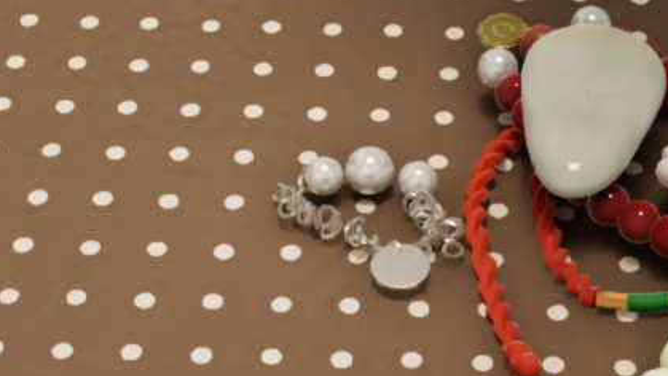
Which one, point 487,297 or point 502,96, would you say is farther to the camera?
point 502,96

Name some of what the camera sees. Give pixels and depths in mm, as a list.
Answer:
- pale green pendant (598, 101): 406 mm
- silver chain (410, 258): 404 mm

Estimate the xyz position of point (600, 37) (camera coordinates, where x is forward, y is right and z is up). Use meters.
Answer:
(0.418, 0.050, 0.028)

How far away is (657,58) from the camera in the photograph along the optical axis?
416 millimetres

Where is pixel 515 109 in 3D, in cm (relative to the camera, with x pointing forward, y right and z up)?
(41.9, 3.4, 1.5)

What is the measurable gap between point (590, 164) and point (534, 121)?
15 mm

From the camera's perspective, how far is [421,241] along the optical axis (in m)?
0.405

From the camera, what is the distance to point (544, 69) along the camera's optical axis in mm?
414

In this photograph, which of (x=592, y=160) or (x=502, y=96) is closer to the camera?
(x=592, y=160)

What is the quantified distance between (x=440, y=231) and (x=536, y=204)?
0.061ft

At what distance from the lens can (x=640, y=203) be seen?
400mm

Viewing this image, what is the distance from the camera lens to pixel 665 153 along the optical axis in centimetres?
40.7

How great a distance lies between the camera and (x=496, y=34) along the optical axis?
435mm

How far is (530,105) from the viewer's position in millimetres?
408

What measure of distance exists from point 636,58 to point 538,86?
20 millimetres

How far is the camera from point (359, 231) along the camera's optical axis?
0.408 meters
